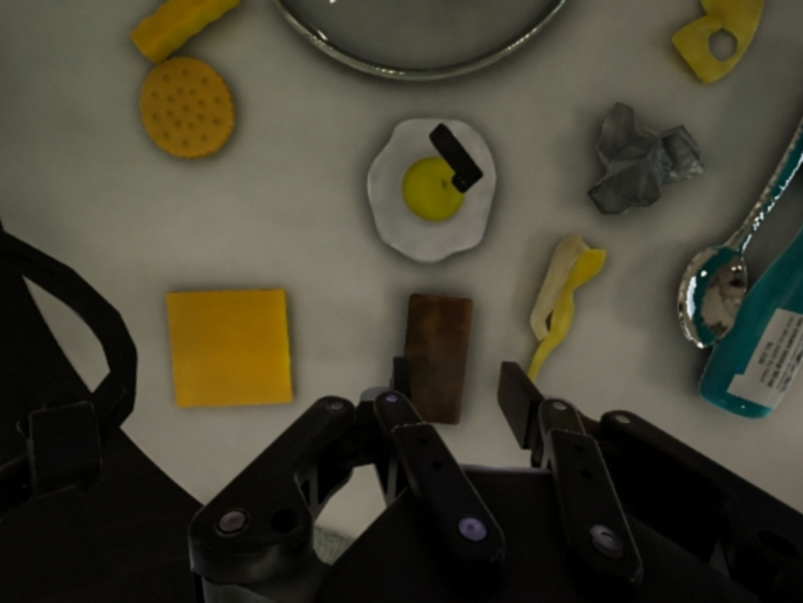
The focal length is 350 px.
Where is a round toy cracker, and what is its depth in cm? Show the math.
Position in the image: (195, 105)
Edge pixels: (187, 58), (187, 158)
Span in pixels = 158 - 58 = 100 px
Actual span ~ 4.7 cm
Depth = focal length * actual span / span in pixels = 350 * 4.7 / 100 = 16.4 cm
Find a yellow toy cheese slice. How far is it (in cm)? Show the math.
Position in the image: (239, 342)
Edge pixels: (171, 350), (289, 344)
Span in pixels = sqrt((289 - 171)**2 + (350 - 344)**2) = 118 px
Actual span ~ 6.5 cm
Depth = focal length * actual span / span in pixels = 350 * 6.5 / 118 = 19.3 cm
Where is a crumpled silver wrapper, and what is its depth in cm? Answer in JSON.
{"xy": [637, 159], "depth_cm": 15.8}
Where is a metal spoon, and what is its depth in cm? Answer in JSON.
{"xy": [704, 320], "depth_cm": 18.0}
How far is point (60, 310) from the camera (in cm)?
19.3
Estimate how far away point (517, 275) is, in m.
0.19
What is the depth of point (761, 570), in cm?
7.0
